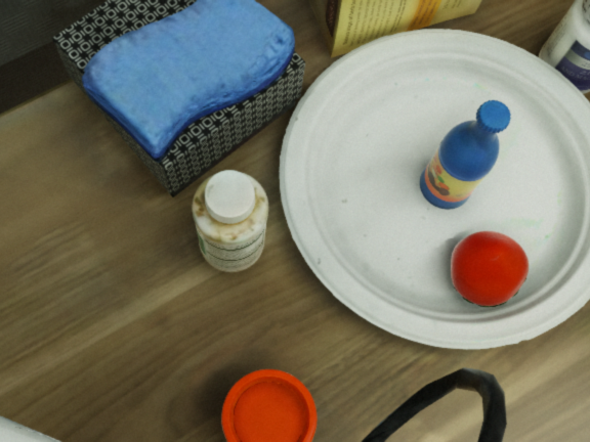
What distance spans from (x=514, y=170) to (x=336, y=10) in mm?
158

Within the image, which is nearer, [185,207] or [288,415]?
[288,415]

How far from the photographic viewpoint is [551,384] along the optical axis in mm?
491

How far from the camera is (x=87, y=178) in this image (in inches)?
20.21

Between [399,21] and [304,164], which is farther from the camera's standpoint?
[399,21]

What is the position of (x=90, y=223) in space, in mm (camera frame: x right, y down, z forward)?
(-132, 2, 504)

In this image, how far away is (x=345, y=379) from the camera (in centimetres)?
48.4

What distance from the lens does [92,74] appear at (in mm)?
443

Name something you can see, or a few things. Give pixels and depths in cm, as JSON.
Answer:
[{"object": "blue sponge", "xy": [186, 78], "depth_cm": 44.8}, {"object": "blue bottle", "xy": [460, 147], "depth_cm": 44.9}, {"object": "red toy strawberry", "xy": [502, 261], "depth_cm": 46.0}]

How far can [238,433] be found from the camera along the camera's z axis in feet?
1.384

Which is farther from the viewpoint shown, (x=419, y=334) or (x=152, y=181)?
(x=152, y=181)

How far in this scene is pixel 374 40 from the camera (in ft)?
1.748

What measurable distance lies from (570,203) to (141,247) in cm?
28.0

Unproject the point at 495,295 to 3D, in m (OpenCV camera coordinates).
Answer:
(0.118, 0.044, 0.473)

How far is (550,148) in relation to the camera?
1.762ft

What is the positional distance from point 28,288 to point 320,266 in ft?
0.600

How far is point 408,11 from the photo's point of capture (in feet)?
1.725

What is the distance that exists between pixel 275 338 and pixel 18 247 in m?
0.173
